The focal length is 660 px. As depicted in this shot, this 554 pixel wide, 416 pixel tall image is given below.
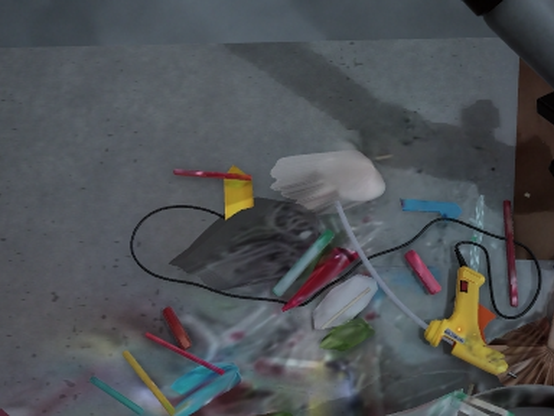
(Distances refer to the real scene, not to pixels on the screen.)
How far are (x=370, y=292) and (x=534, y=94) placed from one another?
1.194ft

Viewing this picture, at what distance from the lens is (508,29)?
595 mm

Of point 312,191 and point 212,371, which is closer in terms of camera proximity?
point 212,371

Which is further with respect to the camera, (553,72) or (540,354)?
(540,354)

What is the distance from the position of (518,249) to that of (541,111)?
17.8 centimetres

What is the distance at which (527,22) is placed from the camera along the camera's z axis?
0.583 metres

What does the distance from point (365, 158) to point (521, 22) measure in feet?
1.177

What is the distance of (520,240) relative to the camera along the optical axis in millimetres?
868

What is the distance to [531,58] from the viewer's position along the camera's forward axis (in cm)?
60.3

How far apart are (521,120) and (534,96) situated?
0.042 m

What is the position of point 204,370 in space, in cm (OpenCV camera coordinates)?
(-9.3, 20.7, 84.5)

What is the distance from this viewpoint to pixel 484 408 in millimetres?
705

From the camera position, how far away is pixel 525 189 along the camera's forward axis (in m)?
0.890

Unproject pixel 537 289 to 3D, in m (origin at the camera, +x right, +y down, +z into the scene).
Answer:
(0.323, 0.101, 0.837)

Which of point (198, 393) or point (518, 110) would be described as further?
point (518, 110)

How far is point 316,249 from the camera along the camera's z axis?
0.877 m

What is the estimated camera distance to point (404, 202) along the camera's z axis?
35.31 inches
